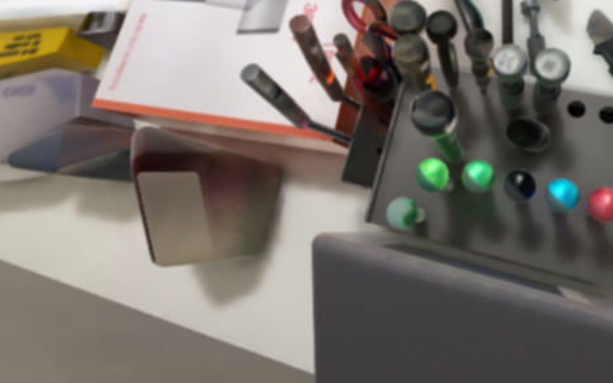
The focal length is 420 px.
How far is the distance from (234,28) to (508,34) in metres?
0.23

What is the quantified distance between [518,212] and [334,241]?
11.1 cm

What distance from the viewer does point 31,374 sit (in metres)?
0.34

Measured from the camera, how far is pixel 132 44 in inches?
16.11

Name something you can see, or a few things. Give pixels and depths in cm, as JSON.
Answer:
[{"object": "dark grey box", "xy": [494, 370], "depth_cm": 21.2}]

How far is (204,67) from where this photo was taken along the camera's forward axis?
0.37 metres

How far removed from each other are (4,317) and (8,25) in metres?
0.29

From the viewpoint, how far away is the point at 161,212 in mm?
341

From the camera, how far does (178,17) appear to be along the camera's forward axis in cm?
39.2

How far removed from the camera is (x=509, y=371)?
8.18 inches

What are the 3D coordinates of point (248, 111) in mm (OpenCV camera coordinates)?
(-40, -65, 350)

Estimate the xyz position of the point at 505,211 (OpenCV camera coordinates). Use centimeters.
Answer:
(12.0, 1.4, 24.2)

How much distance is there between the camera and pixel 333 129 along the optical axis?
306 mm

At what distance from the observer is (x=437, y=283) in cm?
20.0

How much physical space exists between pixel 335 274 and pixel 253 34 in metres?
0.22
